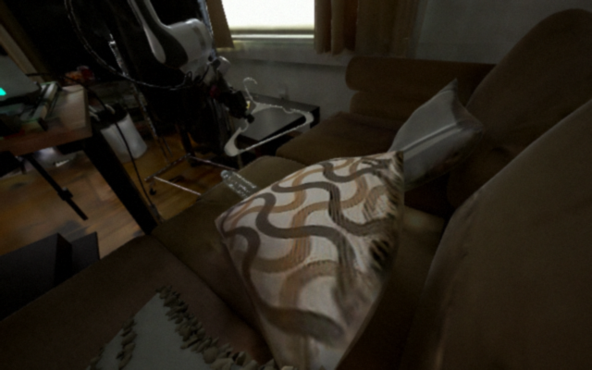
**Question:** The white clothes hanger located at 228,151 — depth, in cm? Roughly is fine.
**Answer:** 72 cm

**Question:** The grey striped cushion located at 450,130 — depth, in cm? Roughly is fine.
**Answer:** 59 cm

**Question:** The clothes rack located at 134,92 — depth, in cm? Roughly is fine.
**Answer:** 125 cm

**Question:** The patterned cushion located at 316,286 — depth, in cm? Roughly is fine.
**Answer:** 28 cm

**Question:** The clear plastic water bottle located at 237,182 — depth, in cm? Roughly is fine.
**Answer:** 72 cm

